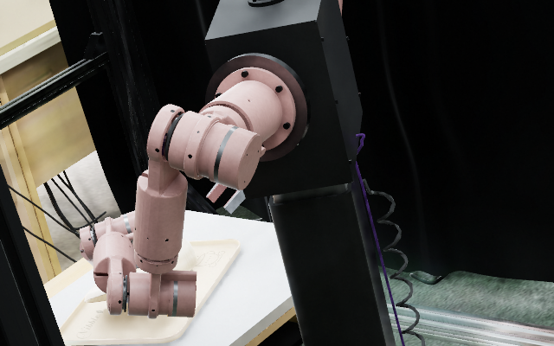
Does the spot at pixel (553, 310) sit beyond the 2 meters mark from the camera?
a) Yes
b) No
a) Yes
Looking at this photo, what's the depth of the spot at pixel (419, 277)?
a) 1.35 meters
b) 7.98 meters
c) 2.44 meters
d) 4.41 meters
d) 4.41 meters
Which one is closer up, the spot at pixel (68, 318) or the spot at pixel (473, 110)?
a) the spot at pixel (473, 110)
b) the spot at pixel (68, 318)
b) the spot at pixel (68, 318)
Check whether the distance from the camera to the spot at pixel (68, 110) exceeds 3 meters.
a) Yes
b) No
a) Yes
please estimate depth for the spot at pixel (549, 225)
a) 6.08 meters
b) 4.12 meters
b) 4.12 meters
